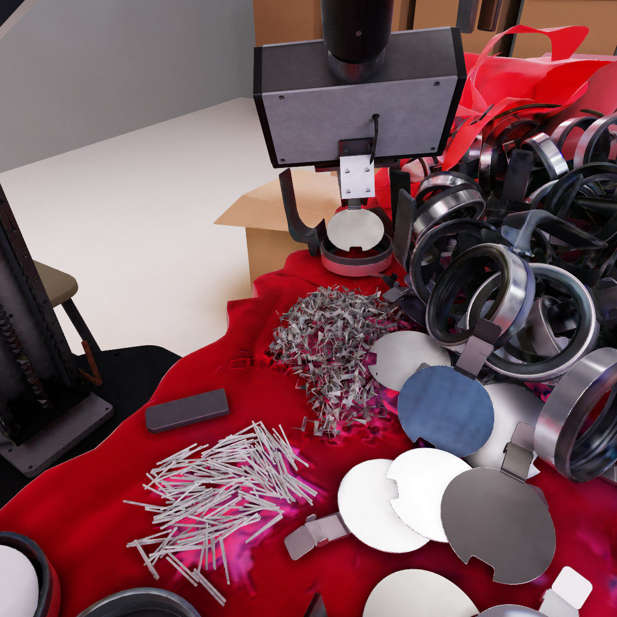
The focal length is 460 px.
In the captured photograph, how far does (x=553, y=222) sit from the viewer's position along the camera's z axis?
0.31 m

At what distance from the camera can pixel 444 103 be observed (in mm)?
324

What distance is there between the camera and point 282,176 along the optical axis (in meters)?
0.45

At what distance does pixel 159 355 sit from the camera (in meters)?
0.97

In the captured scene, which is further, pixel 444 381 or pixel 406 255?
pixel 406 255

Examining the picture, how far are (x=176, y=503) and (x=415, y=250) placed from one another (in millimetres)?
234

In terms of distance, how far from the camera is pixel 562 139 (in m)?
0.48

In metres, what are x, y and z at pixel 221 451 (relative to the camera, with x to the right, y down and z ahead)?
(-0.053, 0.087, 0.276)

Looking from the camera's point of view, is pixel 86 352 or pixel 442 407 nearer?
pixel 442 407

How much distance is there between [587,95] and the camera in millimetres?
521

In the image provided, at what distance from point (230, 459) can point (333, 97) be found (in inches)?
9.79

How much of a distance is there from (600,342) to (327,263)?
0.24m

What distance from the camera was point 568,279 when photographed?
270 mm

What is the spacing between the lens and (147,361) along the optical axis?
3.127ft

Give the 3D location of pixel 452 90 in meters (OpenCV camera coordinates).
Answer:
(0.097, -0.147, 0.313)

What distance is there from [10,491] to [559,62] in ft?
3.50

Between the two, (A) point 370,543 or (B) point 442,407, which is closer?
(A) point 370,543
